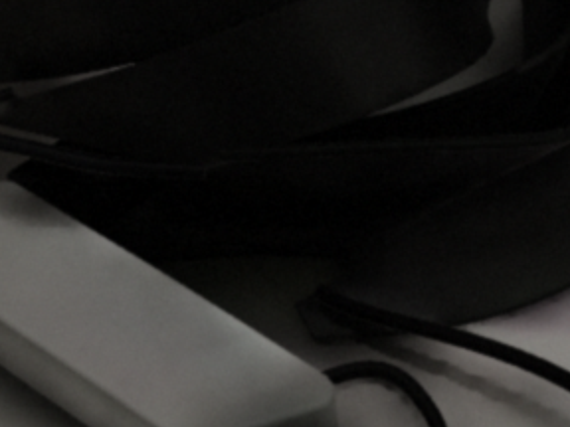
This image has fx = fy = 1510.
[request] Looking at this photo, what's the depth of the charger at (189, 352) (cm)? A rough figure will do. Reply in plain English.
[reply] In camera coordinates, the charger at (189, 352) has a depth of 33 centimeters.
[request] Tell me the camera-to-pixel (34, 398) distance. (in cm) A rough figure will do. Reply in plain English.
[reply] Pixel (34, 398) has a depth from the camera of 35 centimeters.
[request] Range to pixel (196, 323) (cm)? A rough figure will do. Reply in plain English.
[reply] From the lens, pixel (196, 323) is about 33 centimeters away.
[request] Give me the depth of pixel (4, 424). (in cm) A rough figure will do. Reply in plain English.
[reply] Pixel (4, 424) lies at roughly 35 centimeters from the camera.
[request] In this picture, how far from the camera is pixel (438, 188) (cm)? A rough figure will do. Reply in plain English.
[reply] The depth of pixel (438, 188) is 35 centimeters.
